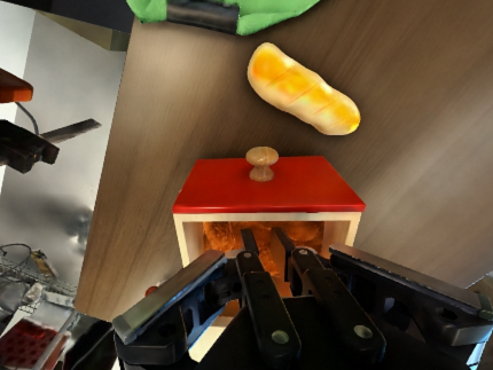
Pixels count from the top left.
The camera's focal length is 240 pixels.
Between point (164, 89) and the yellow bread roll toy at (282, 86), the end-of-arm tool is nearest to the yellow bread roll toy at (282, 86).
